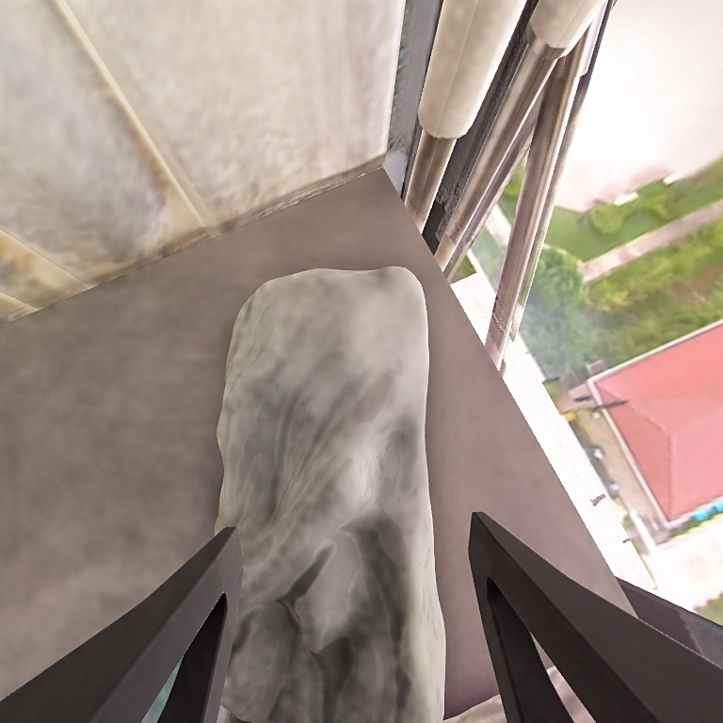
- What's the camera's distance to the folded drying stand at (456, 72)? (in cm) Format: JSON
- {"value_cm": 15.6}
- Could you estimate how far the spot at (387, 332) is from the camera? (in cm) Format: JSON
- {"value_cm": 17.9}
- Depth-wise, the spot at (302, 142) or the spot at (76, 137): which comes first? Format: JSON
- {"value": "spot at (76, 137)"}
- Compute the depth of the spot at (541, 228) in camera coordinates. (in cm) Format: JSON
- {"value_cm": 36.5}
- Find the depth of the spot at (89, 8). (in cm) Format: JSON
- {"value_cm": 12.8}
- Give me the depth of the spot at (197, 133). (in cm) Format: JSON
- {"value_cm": 18.7}
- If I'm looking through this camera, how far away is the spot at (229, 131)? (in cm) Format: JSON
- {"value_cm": 20.3}
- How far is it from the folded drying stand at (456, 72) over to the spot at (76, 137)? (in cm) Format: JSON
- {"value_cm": 14.3}
